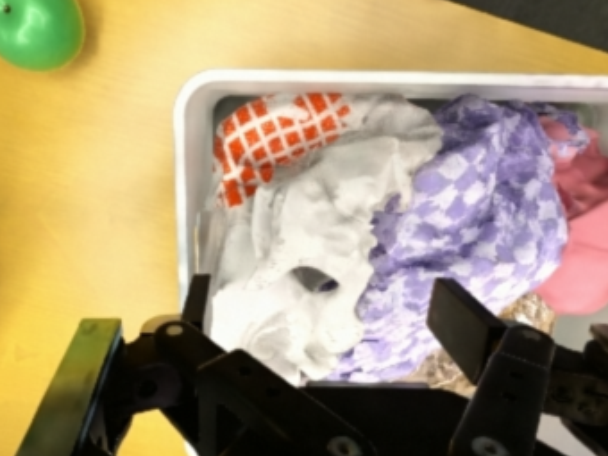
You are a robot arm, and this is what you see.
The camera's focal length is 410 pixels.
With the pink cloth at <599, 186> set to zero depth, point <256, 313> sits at -4.3 in.
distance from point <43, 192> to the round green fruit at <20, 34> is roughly 6.1 in
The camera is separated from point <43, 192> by 14.8 in.
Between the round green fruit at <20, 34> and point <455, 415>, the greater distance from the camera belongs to the round green fruit at <20, 34>.
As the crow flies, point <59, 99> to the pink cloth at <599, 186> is 18.5 in.
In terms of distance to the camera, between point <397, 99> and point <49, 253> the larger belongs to point <49, 253>.
